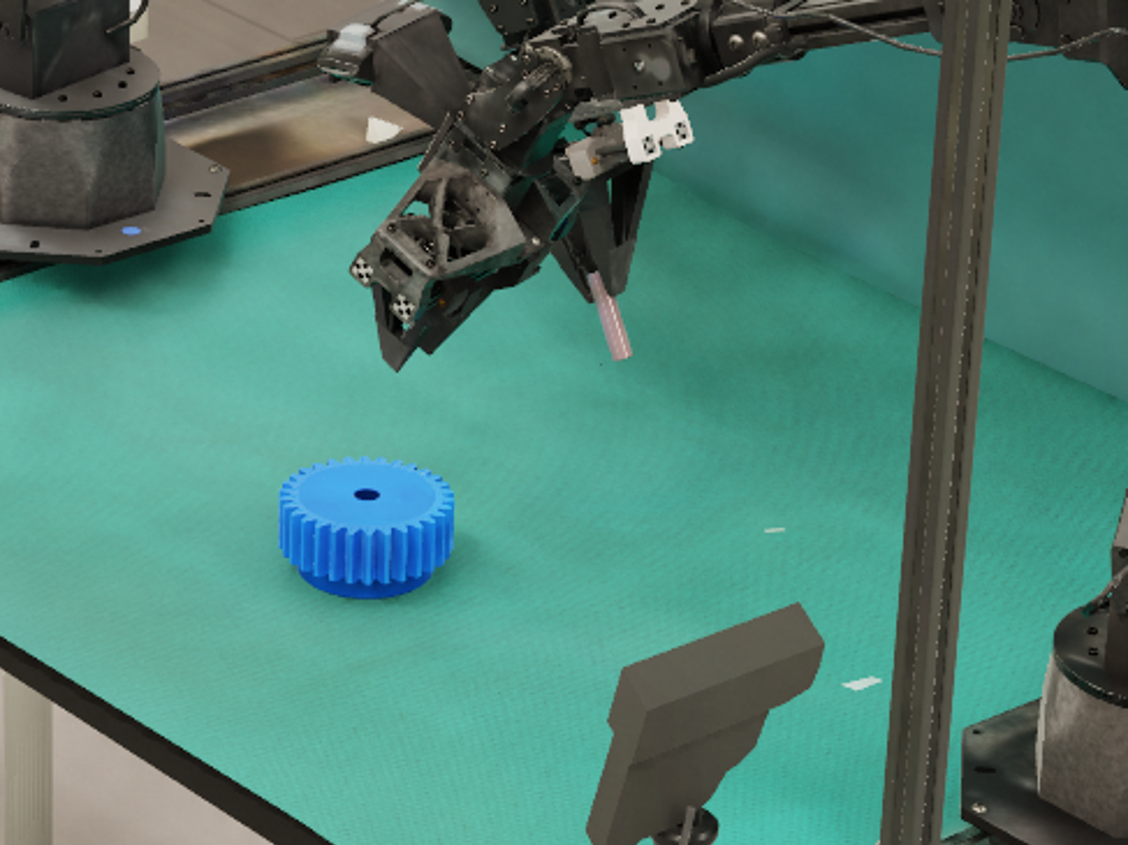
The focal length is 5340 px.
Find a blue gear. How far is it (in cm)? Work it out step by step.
Pixel: (327, 522)
Opposite edges: (278, 527), (453, 527)
Apparent size = 453 - 278 = 175 px
Actual size ≈ 9.7 cm
Depth = focal length * actual size / apparent size = 5340 * 9.7 / 175 = 296.0 cm
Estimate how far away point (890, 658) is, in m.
2.911
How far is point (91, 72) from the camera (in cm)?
331.3
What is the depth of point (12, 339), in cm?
324.6
